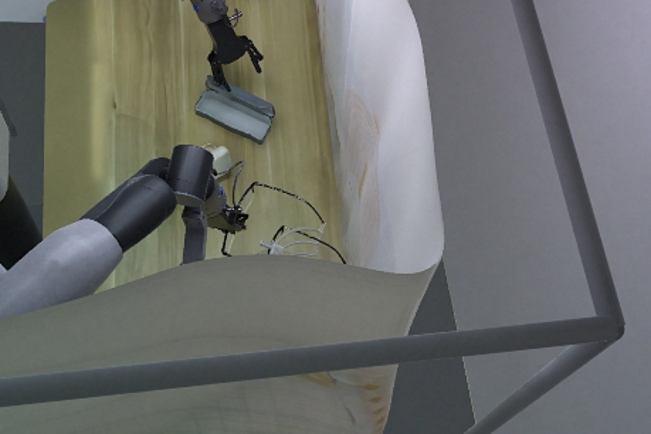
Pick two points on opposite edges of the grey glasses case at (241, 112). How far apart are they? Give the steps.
Actual span ~ 16.0 cm
Edge pixels: (201, 93), (270, 126)
Span in pixels = sqrt((270 - 201)**2 + (126 - 93)**2) = 76 px
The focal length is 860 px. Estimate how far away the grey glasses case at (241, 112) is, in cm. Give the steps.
Depth = focal length * actual span / span in pixels = 860 * 16.0 / 76 = 181.1 cm
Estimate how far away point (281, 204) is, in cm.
175.3
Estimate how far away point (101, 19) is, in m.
1.900
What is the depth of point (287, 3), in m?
1.980
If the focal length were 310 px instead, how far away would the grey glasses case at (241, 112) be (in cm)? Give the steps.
Depth = focal length * actual span / span in pixels = 310 * 16.0 / 76 = 65.3 cm
